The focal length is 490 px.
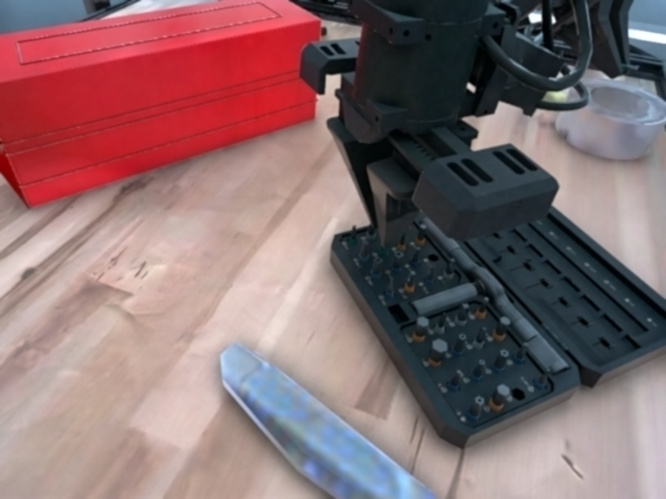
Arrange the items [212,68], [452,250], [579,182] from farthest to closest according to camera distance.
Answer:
[579,182] > [212,68] > [452,250]

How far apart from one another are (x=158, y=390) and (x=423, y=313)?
16.1 centimetres

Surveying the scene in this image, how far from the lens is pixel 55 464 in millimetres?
244

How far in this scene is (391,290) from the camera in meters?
0.308

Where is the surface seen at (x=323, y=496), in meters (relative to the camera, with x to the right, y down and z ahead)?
(-0.005, 0.120, 0.239)

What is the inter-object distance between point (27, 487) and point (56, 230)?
0.193 m

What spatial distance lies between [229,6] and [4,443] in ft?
1.221

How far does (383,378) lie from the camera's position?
0.947 ft

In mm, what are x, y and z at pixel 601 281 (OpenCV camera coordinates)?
(184, 22, 336)

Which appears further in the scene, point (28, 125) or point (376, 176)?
point (28, 125)

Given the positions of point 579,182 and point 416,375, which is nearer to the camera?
point 416,375

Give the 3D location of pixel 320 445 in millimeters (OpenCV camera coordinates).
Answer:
(-6, 96, 240)

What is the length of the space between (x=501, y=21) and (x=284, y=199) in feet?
0.738

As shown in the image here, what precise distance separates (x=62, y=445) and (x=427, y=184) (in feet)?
0.735

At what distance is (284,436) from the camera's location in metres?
0.244

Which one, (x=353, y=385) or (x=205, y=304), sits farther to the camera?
(x=205, y=304)

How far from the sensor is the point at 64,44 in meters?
0.362

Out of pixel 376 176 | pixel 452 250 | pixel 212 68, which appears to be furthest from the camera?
pixel 212 68

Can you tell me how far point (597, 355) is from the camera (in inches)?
11.40

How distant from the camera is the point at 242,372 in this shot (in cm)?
26.7

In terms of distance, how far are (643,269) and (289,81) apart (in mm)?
331

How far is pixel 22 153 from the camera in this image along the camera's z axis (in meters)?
0.353

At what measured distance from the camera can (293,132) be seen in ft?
1.587
